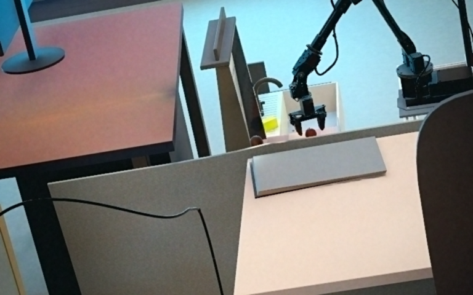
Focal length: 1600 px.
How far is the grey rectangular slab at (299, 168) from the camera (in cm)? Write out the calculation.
Actual span ≈ 30.9 cm
Opposite edges: (252, 178), (380, 152)
Span in the image = sqrt((380 - 252)^2 + (178 - 152)^2) = 131 px
Distance from the camera = focal length * actual span / span in the image = 1600 * 30.9 / 131 = 377.4 cm
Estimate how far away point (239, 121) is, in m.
4.064
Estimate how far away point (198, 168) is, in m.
3.966
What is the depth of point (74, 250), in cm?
410.2
